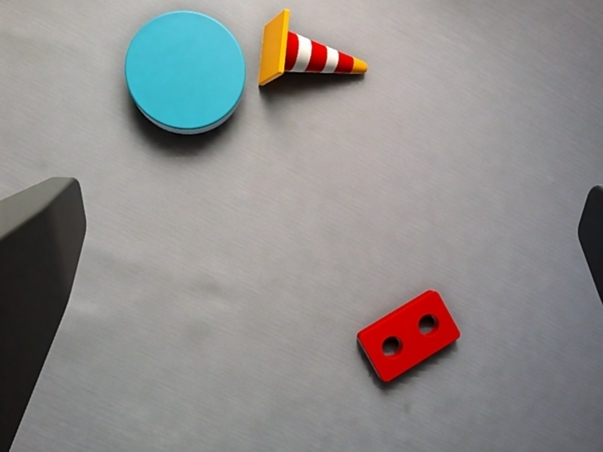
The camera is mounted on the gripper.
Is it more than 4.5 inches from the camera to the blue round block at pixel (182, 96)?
yes
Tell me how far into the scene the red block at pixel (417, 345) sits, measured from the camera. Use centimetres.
~29.3 centimetres
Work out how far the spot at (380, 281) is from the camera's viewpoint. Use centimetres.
~29.8 centimetres
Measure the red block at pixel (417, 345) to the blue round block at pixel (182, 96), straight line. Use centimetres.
~15.4 centimetres
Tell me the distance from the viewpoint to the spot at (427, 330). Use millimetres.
~301 millimetres
